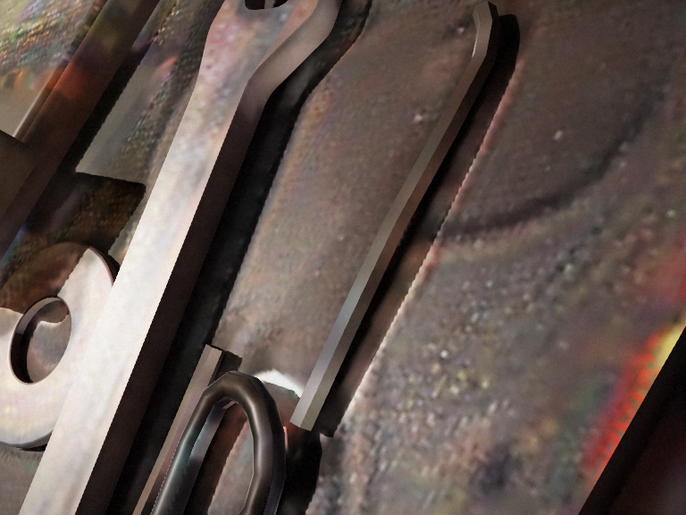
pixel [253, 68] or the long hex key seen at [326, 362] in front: the long hex key seen at [326, 362]
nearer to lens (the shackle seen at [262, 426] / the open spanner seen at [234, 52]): the shackle
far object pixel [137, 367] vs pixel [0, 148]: pixel [0, 148]
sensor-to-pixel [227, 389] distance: 22 cm
